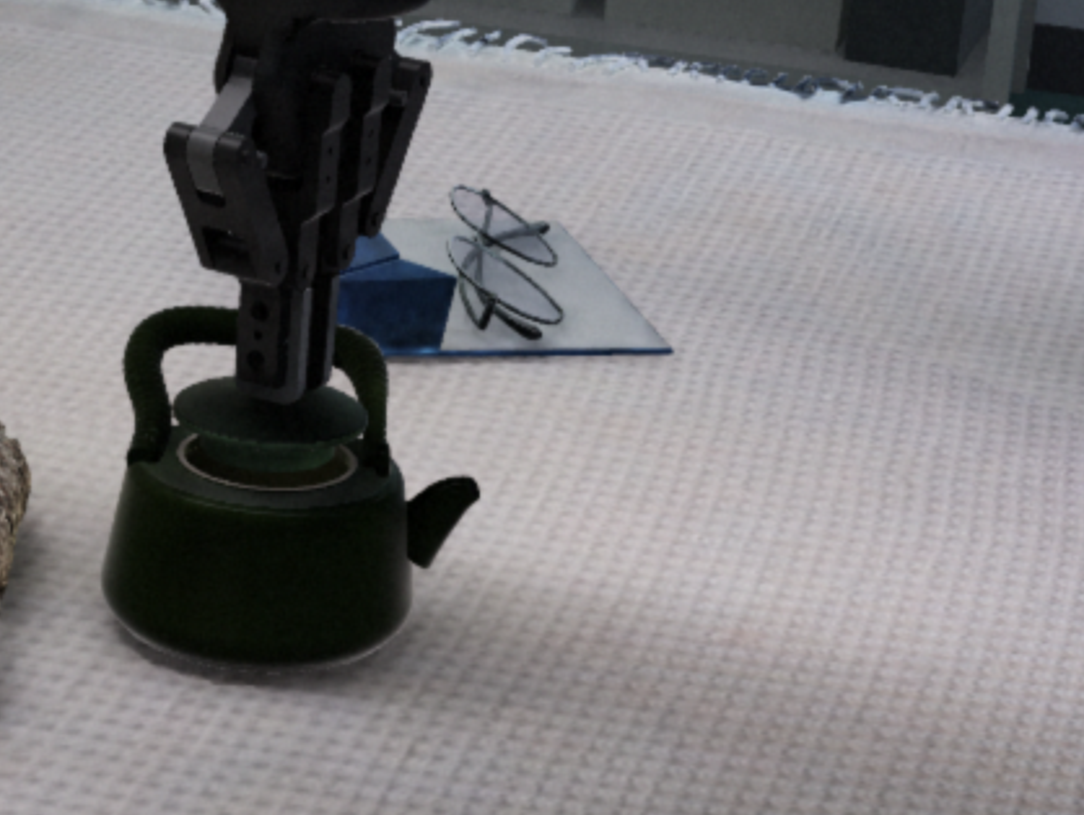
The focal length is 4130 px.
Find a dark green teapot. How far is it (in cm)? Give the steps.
Pixel: (182, 561)
Endpoints: (122, 477), (466, 512)
Span in pixels = √((466 − 122)² + (512 − 477)²) = 346 px
Physical span ≈ 10.9 cm
Distance from the camera = focal length × physical span ÷ span in pixels = 4130 × 10.9 ÷ 346 = 130.1 cm
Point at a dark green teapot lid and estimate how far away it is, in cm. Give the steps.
Pixel: (268, 426)
Endpoints: (176, 418), (359, 433)
Span in pixels = √((359 − 176)² + (433 − 418)²) = 184 px
Physical span ≈ 5.7 cm
Distance from the camera = focal length × physical span ÷ span in pixels = 4130 × 5.7 ÷ 184 = 127.9 cm
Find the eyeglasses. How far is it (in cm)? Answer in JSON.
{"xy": [488, 227], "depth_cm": 165.7}
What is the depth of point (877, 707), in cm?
129.0
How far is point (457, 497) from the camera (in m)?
1.29
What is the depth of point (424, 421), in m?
1.50
